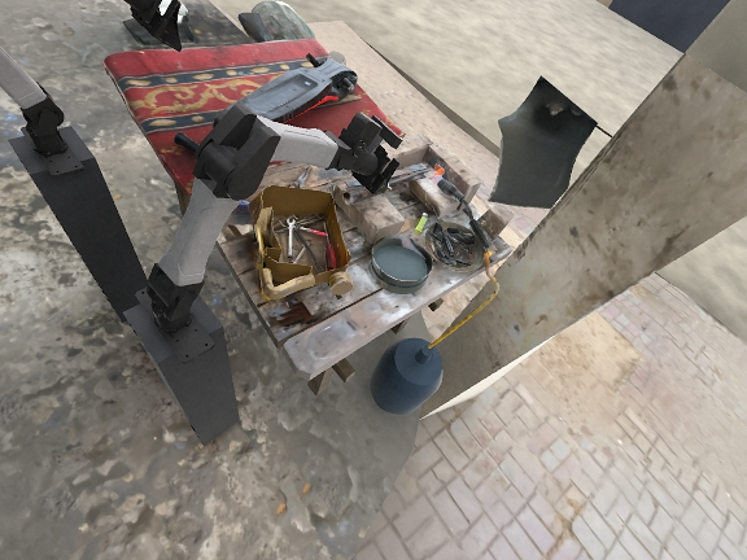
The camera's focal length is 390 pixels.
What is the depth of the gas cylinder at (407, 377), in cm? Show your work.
Physical span ≈ 22.0 cm
Edges: (383, 353), (427, 397)
Span in pixels = sqrt((427 - 383)^2 + (397 - 353)^2) = 62 px
Distance from the camera = focal length * physical span / span in pixels = 390 * 22.0 / 62 = 138.4 cm
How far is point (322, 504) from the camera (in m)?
1.356
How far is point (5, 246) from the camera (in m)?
1.582
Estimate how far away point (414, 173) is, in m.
1.192
